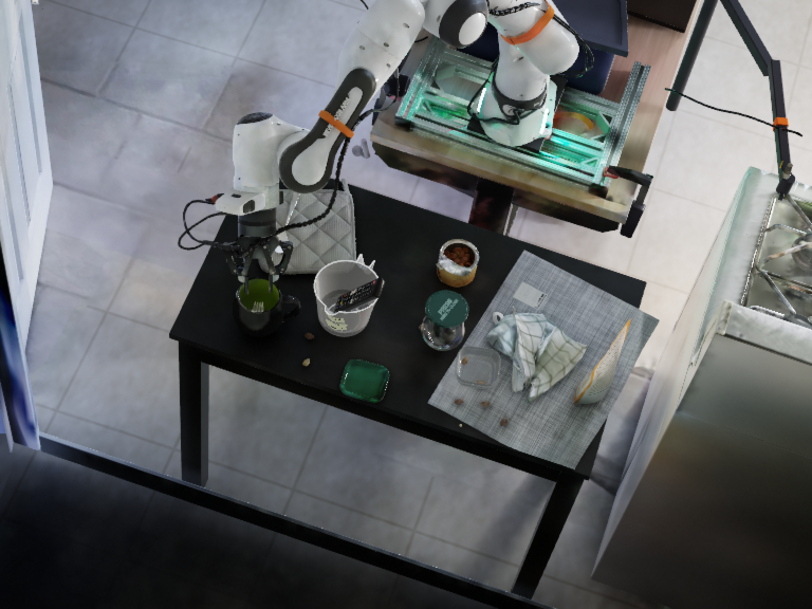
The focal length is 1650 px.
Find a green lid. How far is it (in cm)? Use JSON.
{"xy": [447, 306], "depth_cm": 334.5}
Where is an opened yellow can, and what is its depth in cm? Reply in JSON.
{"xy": [445, 270], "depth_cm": 347.1}
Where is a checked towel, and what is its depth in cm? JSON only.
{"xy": [524, 332], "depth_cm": 341.2}
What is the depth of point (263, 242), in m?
3.212
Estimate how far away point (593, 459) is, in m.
3.322
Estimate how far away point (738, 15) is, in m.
3.415
